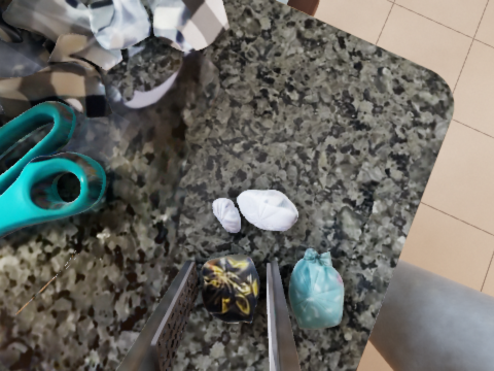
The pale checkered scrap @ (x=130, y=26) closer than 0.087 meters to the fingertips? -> no
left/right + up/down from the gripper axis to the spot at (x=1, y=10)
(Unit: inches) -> 5.7 inches to the left, 6.5 inches up
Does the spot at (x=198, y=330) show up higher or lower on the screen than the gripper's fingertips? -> lower
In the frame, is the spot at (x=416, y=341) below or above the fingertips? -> below
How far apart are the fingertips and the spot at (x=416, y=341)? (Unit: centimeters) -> 28.2 centimeters
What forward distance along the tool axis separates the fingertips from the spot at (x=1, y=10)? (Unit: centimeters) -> 4.4 centimeters
